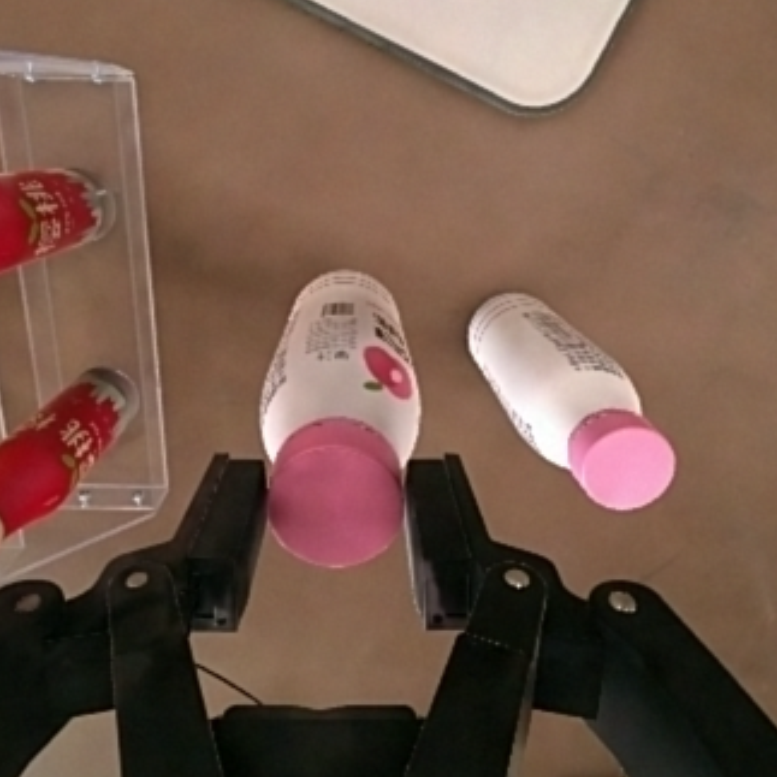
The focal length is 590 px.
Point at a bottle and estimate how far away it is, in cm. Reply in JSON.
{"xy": [357, 362], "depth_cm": 19.9}
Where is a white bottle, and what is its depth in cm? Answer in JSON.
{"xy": [547, 364], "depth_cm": 29.2}
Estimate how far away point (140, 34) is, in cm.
37.5
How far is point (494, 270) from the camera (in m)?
0.419
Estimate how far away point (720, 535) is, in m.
0.482
